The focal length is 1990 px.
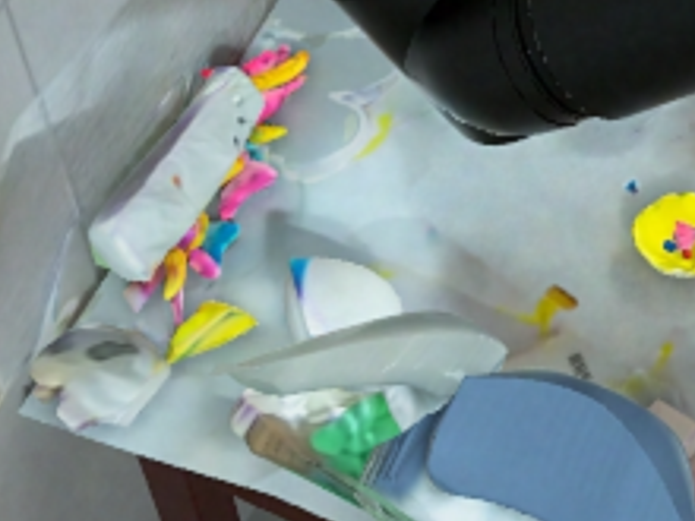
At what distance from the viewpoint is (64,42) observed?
1145 mm

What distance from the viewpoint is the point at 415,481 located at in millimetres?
1107

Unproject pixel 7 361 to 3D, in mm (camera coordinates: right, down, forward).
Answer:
(-210, 63, 1224)

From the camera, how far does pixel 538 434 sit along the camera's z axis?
107.5 centimetres

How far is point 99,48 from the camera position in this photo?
46.78 inches

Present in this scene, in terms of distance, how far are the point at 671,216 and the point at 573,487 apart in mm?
258

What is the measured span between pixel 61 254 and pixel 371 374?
25.9 cm

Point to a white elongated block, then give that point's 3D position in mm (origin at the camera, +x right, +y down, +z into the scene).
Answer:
(232, 108), at (-75, -98, 1292)

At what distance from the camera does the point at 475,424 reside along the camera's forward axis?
3.534 feet

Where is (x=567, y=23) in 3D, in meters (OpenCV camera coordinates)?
(0.092, -0.100, 0.849)

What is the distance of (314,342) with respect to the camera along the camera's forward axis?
1089mm

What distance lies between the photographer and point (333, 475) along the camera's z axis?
3.731ft

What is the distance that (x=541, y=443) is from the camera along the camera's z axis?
42.32 inches

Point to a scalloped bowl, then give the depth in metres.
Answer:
[652,235], 1.264 metres
